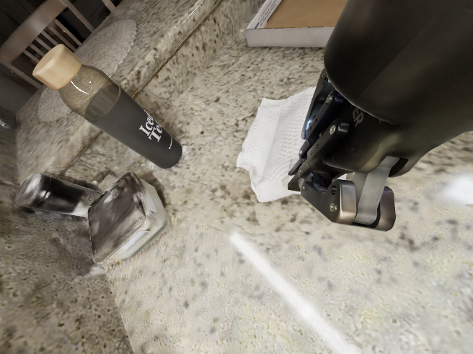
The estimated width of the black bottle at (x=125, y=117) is 6.7cm.
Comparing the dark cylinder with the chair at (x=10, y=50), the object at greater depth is the chair.
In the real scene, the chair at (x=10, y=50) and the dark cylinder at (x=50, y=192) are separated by 108.7cm, point to point.
